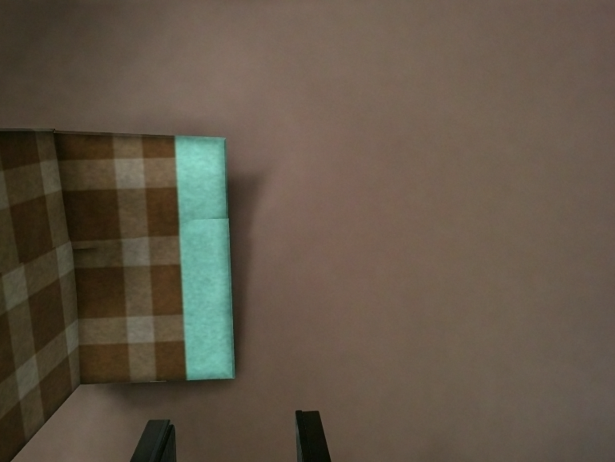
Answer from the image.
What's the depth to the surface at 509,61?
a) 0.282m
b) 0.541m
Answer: a) 0.282m
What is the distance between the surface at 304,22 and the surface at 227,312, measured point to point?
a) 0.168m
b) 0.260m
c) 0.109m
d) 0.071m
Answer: a) 0.168m
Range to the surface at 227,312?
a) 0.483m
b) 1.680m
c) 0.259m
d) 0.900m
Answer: c) 0.259m
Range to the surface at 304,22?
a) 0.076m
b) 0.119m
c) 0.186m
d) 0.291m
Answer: d) 0.291m
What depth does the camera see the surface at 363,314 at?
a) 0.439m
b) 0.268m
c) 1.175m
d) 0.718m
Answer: b) 0.268m
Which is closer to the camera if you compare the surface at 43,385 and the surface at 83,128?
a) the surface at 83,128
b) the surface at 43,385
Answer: b) the surface at 43,385
